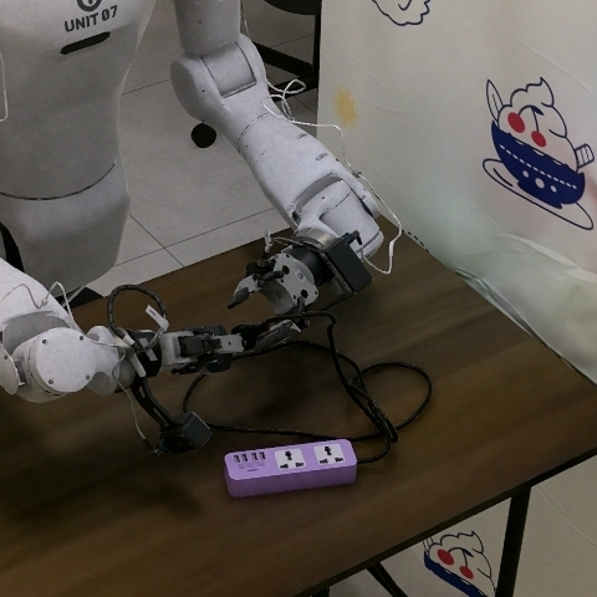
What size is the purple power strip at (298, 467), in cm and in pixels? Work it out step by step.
True span ~ 16.4 cm
Edge pixels: (225, 476), (356, 460)
Span in pixels = sqrt((356 - 225)**2 + (476 - 460)**2) = 132 px
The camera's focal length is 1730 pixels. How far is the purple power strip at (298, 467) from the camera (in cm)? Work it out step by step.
Distance from the camera = focal length * true span / span in pixels = 1730 * 16.4 / 132 = 214.9 cm
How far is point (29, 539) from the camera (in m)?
2.059
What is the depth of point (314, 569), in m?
2.030
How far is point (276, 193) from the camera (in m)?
2.330
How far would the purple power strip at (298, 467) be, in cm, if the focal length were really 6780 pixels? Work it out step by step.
Distance from the camera = focal length * true span / span in pixels = 6780 * 16.4 / 132 = 842.4 cm
